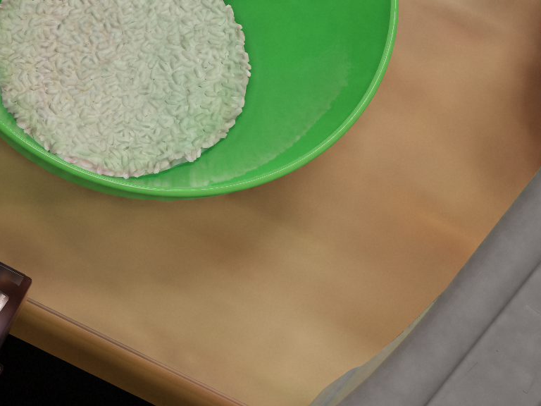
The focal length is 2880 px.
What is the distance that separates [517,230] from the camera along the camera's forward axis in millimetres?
652

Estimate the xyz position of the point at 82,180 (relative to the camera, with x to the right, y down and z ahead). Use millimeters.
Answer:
(-58, -7, 890)

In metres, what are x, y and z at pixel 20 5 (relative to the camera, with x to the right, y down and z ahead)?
(-0.084, -0.066, 0.971)

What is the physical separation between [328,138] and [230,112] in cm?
7.3

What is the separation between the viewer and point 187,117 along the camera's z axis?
0.969m

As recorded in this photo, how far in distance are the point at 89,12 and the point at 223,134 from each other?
0.062m

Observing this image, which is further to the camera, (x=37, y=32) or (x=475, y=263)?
(x=37, y=32)

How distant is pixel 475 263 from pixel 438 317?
1.7 cm

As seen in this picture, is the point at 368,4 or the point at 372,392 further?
the point at 368,4

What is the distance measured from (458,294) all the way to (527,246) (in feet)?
0.072

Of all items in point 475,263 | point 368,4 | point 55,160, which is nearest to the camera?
point 475,263

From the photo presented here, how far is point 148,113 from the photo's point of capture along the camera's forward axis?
3.169 feet

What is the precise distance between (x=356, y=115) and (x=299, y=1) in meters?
0.076

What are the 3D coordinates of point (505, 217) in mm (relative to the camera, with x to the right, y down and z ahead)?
(54, 3, 656)

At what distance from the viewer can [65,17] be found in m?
0.973

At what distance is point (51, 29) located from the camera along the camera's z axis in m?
0.969

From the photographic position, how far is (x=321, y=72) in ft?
3.147

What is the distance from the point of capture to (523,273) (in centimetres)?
65.5

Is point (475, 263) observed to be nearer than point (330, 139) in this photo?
Yes

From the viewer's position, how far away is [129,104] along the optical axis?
965 mm

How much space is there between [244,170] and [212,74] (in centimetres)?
5.3

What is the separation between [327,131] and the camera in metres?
0.922

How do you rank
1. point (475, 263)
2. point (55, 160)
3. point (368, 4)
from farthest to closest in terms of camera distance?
point (368, 4) → point (55, 160) → point (475, 263)
